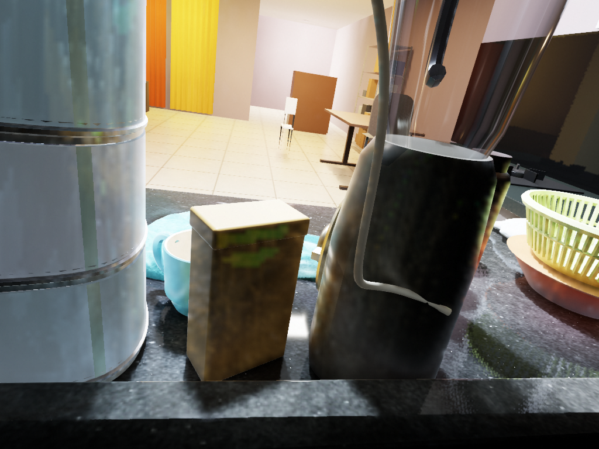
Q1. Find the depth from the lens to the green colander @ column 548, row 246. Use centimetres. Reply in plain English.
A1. Maybe 54.9 centimetres.

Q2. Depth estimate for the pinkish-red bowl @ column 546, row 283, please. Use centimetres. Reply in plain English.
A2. 55.6 centimetres, roughly.

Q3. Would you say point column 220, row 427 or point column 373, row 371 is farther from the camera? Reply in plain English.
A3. Point column 373, row 371 is the more distant one.

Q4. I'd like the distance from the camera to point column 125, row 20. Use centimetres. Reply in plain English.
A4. Roughly 22.7 centimetres from the viewpoint.

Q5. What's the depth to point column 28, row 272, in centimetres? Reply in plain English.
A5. It's about 24.1 centimetres away.

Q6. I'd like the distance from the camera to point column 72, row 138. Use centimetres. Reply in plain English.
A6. It's 22.3 centimetres away.

